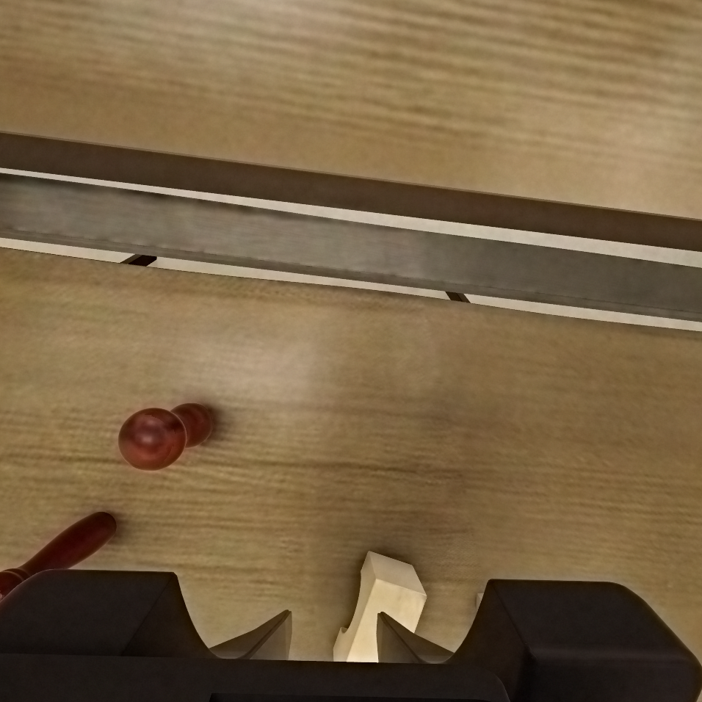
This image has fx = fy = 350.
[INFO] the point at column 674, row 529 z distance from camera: 8.6 inches
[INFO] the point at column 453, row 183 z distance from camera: 3.3 inches
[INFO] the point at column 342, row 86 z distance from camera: 3.2 inches
